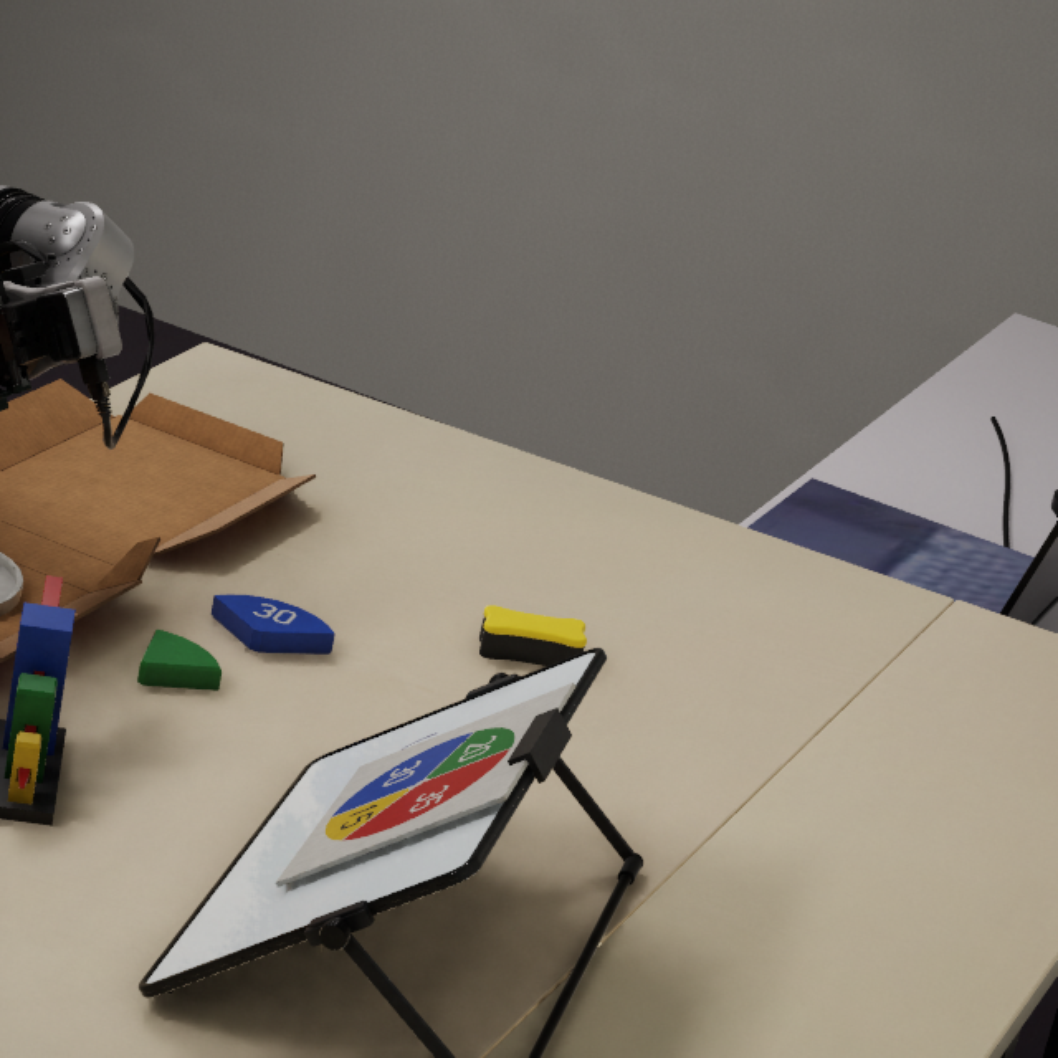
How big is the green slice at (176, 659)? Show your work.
True size ~ 4.7 cm
Opposite edges: (142, 656), (218, 663)
Size in pixels = sqrt((218 - 142)**2 + (663 - 656)**2) = 76 px
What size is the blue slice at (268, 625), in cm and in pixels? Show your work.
True size ~ 8.2 cm
Opposite edges: (213, 616), (333, 636)
Size in pixels = sqrt((333 - 213)**2 + (636 - 616)**2) = 122 px
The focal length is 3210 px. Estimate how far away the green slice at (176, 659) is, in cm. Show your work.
Depth = focal length * true size / size in pixels = 3210 * 4.7 / 76 = 198.5 cm
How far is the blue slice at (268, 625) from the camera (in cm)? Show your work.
Depth = focal length * true size / size in pixels = 3210 * 8.2 / 122 = 215.8 cm
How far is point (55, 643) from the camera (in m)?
1.848
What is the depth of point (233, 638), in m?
2.082
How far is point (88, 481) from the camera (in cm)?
225.6
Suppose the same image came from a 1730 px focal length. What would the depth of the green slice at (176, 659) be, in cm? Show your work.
Depth = focal length * true size / size in pixels = 1730 * 4.7 / 76 = 107.0 cm
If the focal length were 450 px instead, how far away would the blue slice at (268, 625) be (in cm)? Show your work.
Depth = focal length * true size / size in pixels = 450 * 8.2 / 122 = 30.2 cm
